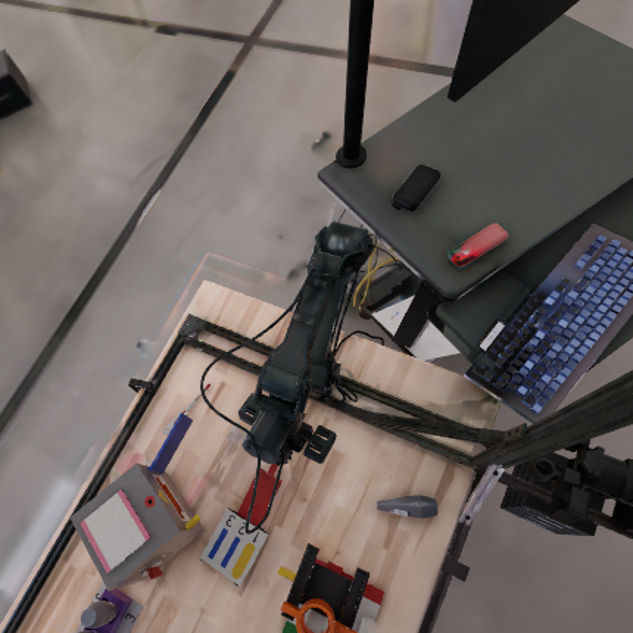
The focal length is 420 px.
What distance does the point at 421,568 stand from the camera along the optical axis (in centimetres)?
78.6

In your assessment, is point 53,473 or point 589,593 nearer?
point 589,593

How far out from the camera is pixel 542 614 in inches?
55.80

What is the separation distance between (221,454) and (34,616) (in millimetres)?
533

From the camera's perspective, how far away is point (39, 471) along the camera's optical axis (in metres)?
1.721

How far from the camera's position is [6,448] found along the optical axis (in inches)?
70.12

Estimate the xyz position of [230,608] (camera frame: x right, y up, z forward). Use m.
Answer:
(-0.173, -0.590, 0.760)

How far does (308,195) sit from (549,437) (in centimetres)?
195.7

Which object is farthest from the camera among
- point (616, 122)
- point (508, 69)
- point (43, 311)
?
point (43, 311)

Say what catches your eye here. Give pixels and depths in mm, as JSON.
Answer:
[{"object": "pink case", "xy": [487, 240], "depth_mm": 920}, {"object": "keyboard", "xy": [557, 309], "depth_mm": 931}, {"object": "grey box", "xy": [117, 536], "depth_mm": 691}, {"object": "oven", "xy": [153, 504], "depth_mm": 720}]

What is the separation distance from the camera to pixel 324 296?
0.646 m

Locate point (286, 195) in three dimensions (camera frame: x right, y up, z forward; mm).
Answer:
(-180, 629, 2335)

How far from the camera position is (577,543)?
151.5 cm

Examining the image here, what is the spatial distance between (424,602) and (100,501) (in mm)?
648

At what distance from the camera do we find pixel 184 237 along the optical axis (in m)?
2.265

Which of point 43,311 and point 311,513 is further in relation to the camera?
point 43,311

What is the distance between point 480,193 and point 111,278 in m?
1.880

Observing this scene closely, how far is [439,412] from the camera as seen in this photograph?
92.4 cm
